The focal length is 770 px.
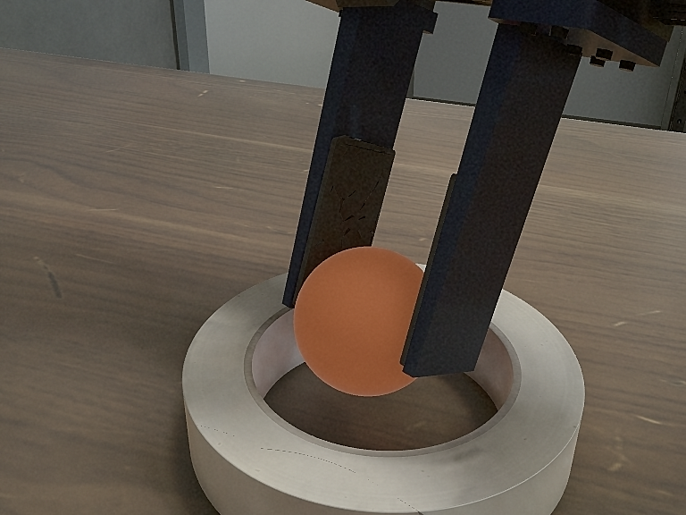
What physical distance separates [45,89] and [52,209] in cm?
19.3

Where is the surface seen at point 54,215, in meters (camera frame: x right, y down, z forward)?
(-0.135, -0.019, 0.363)

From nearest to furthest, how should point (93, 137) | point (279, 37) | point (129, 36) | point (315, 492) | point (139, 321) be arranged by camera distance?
point (315, 492) < point (139, 321) < point (93, 137) < point (129, 36) < point (279, 37)

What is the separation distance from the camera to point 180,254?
332mm

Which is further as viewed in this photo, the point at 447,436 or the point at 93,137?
the point at 93,137

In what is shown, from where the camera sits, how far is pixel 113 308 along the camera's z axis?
11.65 inches

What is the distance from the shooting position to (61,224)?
35.5cm

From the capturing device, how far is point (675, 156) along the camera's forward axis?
43.1 cm

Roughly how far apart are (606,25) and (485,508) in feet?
0.370

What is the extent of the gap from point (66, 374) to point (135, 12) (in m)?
1.204

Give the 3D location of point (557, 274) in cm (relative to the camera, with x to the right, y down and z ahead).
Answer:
(8.9, 0.7, 32.0)

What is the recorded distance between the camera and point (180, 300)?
11.84 inches

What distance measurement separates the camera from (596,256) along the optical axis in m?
0.334

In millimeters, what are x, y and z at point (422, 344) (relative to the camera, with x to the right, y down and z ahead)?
(20, 22, 192)

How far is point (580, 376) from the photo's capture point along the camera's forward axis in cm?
22.2

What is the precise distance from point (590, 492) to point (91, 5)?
47.56 inches

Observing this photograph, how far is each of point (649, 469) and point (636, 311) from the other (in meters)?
0.086

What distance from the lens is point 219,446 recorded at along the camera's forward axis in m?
0.197

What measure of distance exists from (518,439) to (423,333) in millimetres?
39

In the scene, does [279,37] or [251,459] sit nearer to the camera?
[251,459]

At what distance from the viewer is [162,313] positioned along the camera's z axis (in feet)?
0.962

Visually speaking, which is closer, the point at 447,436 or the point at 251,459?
the point at 251,459

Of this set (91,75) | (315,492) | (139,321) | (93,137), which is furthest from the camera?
(91,75)
